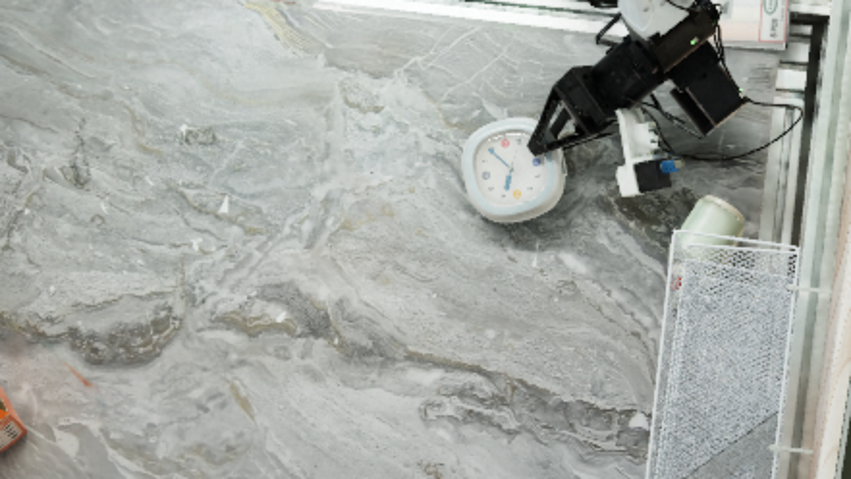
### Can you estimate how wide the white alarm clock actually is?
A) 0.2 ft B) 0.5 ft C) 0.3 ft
C) 0.3 ft

